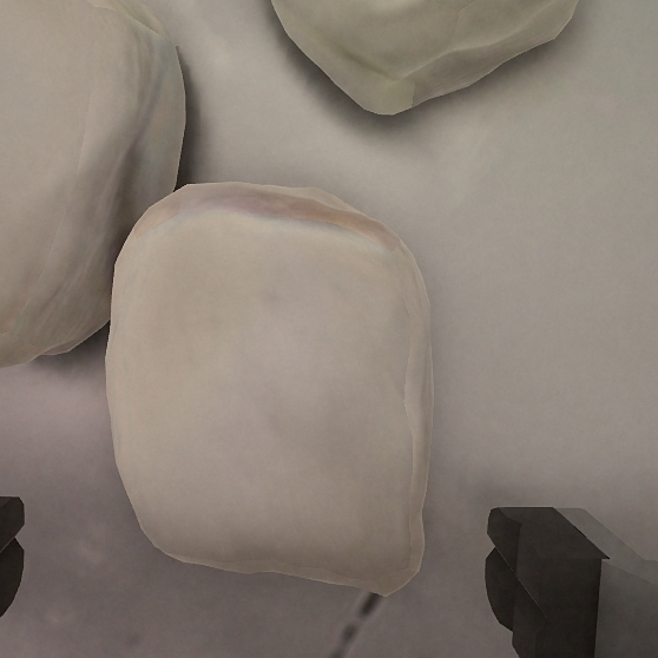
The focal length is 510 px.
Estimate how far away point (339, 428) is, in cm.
9.8
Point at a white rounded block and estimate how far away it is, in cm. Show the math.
Pixel: (324, 335)
Edges: (256, 572), (282, 186)
Apparent size = √((282 - 256)² + (572 - 186)²) = 387 px
True size ≈ 7.7 cm
Depth = focal length · true size / apparent size = 510 · 7.7 / 387 = 10.1 cm
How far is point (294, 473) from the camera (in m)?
0.10
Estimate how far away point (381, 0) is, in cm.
9.2
